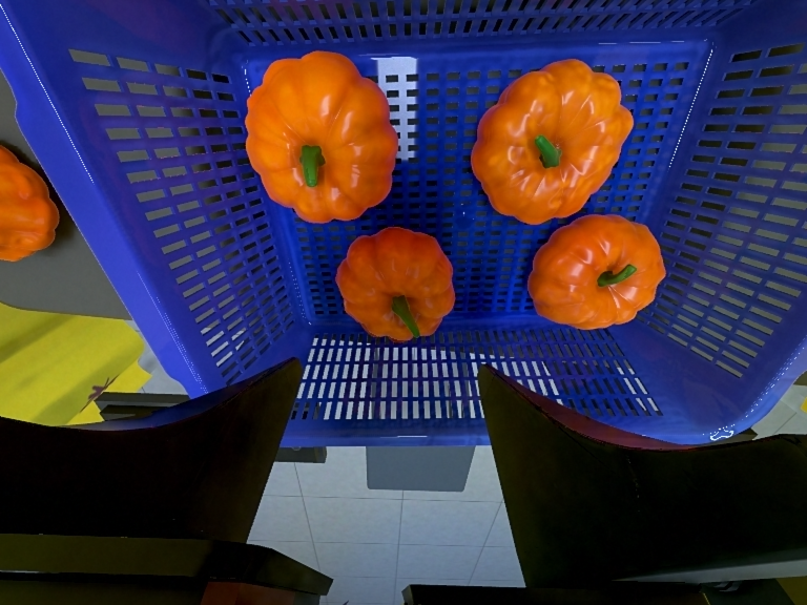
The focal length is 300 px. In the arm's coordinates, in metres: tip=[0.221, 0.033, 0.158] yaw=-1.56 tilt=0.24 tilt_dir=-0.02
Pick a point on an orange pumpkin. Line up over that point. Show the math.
Orange pumpkin: at (406, 267)
Spot straight below the gripper: (394, 291)
Gap right in the picture ~ 0.007 m
Gap up in the picture ~ 0.019 m
Picture right, in the arm's axes = (cos(yaw), sin(yaw)) = (cos(-1.56), sin(-1.56)) = (0.011, -1.000)
Picture up, in the arm's axes = (-sin(yaw), cos(yaw)) = (1.000, 0.011)
Move = gap right * picture right + gap up * picture up = 0.007 * (0.011, -1.000) + 0.019 * (1.000, 0.011) = (0.019, -0.007) m
New position = tip + move = (0.221, 0.033) + (0.019, -0.007) = (0.240, 0.026) m
Distance to move = sqrt(0.019**2 + (-0.007)**2) = 0.02025 m
Lined up before moving (within 0.02 m)? 0.02025 >= 0.02, so no
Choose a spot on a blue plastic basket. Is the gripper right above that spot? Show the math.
Blue plastic basket: at (687, 381)
Spot straight below the gripper: (394, 291)
Gap right in the picture ~ 0.200 m
Gap up in the picture ~ -0.049 m
Picture right, in the arm's axes = (cos(yaw), sin(yaw)) = (cos(-1.56), sin(-1.56)) = (0.011, -1.000)
Picture up, in the arm's axes = (-sin(yaw), cos(yaw)) = (1.000, 0.011)
Move = gap right * picture right + gap up * picture up = 0.200 * (0.011, -1.000) + (-0.049) * (1.000, 0.011) = (-0.047, -0.201) m
New position = tip + move = (0.221, 0.033) + (-0.047, -0.201) = (0.174, -0.168) m
Distance to move = sqrt((-0.047)**2 + (-0.201)**2) = 0.206 m
Lined up (within 0.02 m)? 0.206 >= 0.02, so no
